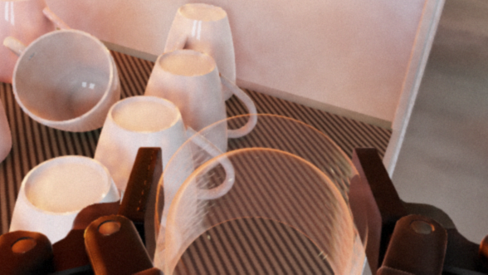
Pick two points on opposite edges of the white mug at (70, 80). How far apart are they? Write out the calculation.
Actual size ≈ 8.1 cm
Opposite edges: (12, 88), (118, 74)
Apparent size = √((118 - 12)² + (88 - 74)²) = 107 px
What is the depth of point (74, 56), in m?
0.477
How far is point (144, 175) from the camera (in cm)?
15.6
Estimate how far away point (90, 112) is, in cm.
41.8
